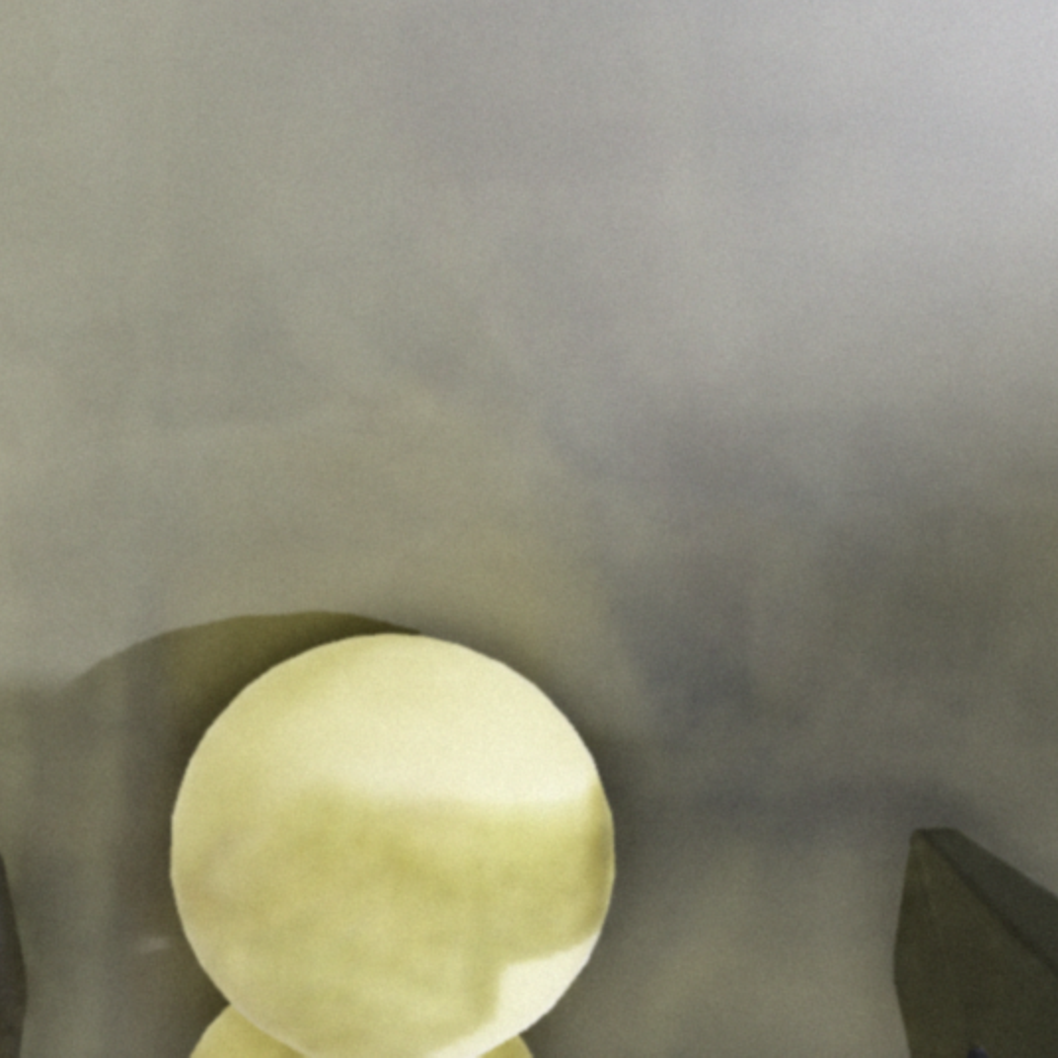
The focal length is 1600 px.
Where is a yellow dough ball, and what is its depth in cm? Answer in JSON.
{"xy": [320, 906], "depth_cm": 10.4}
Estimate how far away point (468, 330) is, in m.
0.11
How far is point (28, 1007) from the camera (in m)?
0.14
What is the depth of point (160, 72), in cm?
10.4
